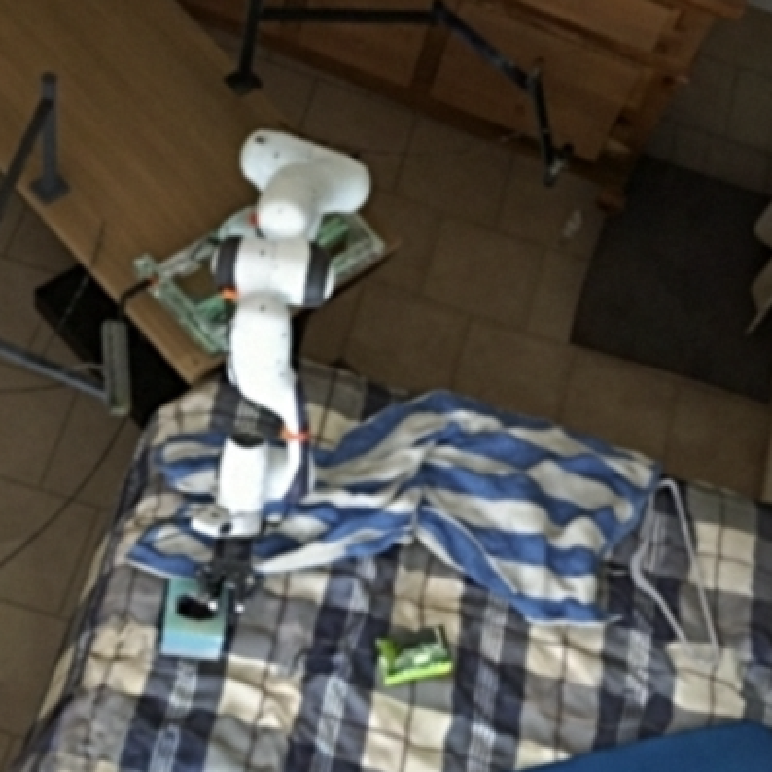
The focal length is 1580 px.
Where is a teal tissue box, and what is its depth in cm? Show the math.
Pixel: (197, 638)
Opposite edges: (165, 615), (225, 622)
Apparent span = √((225 - 165)² + (622 - 615)²) = 60 px
True span ≈ 11.2 cm
Distance = focal length · true span / apparent span = 1580 · 11.2 / 60 = 294.9 cm
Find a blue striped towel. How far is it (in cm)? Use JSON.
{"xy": [424, 475], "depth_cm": 334.4}
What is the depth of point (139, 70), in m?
3.586
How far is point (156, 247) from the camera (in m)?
3.394
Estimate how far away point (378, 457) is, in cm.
331.8
